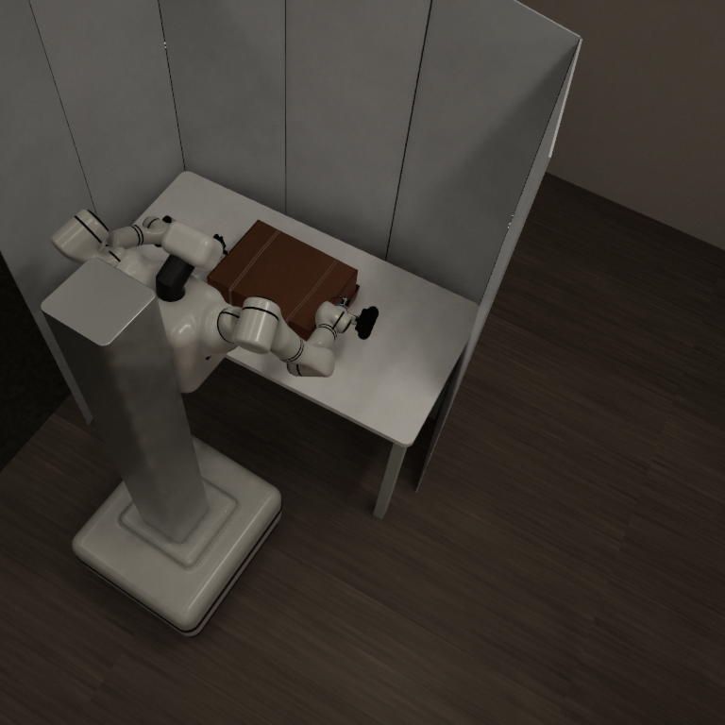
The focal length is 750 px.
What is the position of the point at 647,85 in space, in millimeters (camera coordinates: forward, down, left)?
(3321, -1229, -1262)

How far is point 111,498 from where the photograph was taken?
8.303 ft

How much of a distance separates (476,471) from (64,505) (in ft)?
5.217

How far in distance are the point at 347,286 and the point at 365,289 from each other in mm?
173

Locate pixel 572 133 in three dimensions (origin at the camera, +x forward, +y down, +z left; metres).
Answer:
(3.691, -1.128, -1.035)

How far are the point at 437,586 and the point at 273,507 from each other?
0.694 m

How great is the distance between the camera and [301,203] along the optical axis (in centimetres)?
266.3

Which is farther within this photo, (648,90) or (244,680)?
(648,90)

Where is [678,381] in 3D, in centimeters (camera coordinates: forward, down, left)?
(332.7, 8.6, -140.3)

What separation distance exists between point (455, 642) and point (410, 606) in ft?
0.656

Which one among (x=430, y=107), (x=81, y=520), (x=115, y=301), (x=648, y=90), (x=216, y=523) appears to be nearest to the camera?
(x=115, y=301)

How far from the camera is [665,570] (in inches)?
113.02

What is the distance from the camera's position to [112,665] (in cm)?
253.2

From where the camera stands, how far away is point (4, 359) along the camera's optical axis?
3093 millimetres

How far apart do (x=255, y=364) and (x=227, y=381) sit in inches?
32.95

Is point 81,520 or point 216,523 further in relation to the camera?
point 81,520

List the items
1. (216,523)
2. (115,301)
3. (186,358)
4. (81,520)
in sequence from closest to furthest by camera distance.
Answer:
1. (115,301)
2. (186,358)
3. (216,523)
4. (81,520)

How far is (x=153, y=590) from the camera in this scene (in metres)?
2.384

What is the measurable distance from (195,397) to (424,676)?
1.390 metres

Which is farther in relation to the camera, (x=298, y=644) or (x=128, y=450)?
(x=298, y=644)

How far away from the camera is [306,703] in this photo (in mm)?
2522

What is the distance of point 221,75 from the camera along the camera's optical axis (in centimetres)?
231.8

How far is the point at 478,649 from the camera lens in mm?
2660
